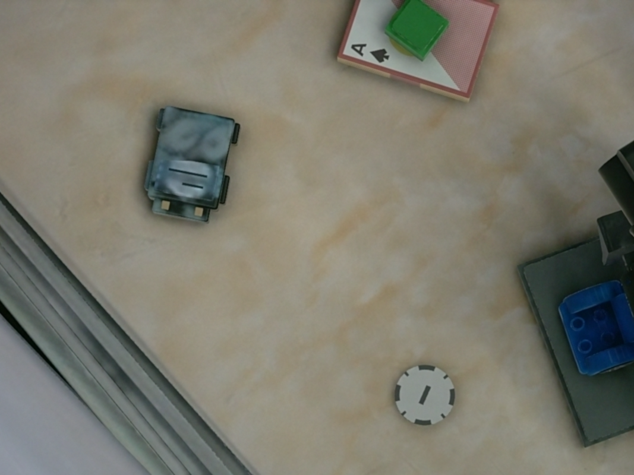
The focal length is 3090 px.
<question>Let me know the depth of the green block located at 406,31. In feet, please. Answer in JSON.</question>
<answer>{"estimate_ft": 6.6}</answer>
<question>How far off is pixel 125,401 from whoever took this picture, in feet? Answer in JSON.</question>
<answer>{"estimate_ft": 6.8}</answer>
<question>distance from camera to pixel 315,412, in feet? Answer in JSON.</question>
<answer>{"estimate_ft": 6.7}</answer>
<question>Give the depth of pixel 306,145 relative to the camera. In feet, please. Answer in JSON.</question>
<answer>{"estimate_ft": 6.7}</answer>
